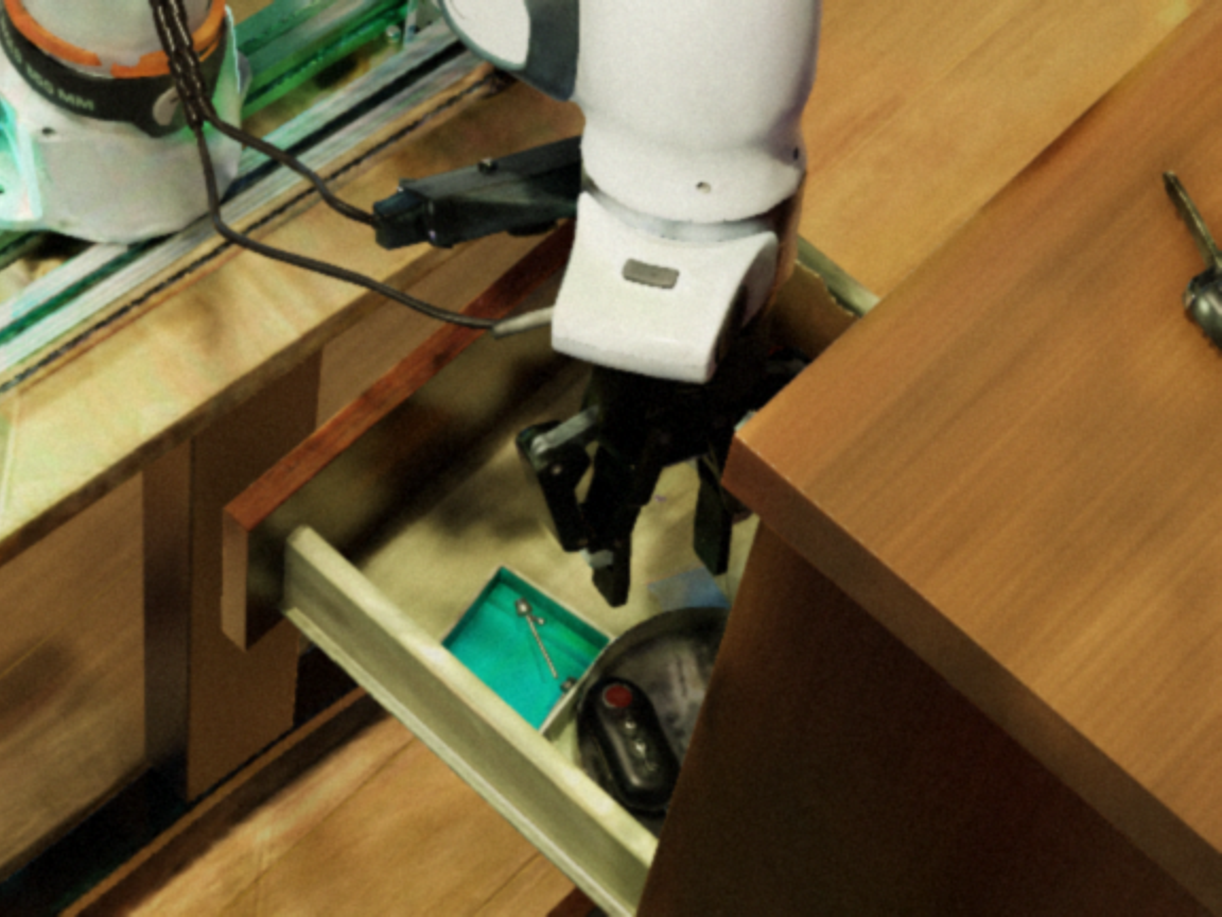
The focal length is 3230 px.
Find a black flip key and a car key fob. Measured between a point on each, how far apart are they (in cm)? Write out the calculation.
Black flip key: at (1210, 281), depth ~ 104.8 cm
Car key fob: at (618, 716), depth ~ 150.2 cm
Gap across the image ~ 24.0 cm
Depth gap = 150.2 - 104.8 = 45.4 cm
Total distance = sqrt(gap across the image**2 + depth gap**2) = sqrt(24.0**2 + 45.4**2) = 51.4 cm
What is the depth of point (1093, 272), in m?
1.061
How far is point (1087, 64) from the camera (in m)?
2.956
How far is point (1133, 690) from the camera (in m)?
0.987
